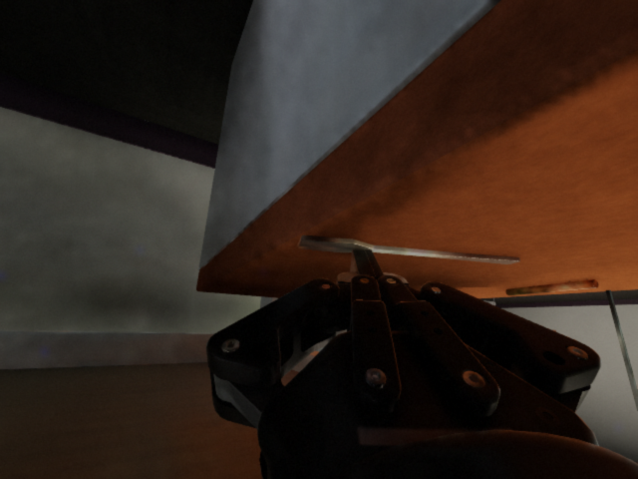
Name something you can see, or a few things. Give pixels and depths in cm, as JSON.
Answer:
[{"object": "utensil", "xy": [348, 247], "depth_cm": 16.5}]

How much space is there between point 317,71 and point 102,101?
37.59 inches

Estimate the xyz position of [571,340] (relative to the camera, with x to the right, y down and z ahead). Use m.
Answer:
(0.085, 0.034, 0.093)

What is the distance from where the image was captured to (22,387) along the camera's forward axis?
0.30 meters

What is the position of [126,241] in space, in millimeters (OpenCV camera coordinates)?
(-552, 7, 792)

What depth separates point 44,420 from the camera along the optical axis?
8.21 inches

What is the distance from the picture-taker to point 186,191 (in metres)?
0.91

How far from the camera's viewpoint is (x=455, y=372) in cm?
7.4

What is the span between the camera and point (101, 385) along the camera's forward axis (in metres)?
0.32

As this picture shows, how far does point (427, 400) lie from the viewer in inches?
2.86

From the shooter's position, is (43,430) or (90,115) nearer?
(43,430)

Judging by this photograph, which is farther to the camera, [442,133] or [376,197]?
[376,197]

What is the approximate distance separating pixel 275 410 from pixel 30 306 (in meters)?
0.91

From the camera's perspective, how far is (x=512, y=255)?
18.2 cm

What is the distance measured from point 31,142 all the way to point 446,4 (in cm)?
104.9

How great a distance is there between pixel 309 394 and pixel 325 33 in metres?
0.20

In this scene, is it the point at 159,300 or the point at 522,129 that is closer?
the point at 522,129

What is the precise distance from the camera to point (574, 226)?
0.417 ft
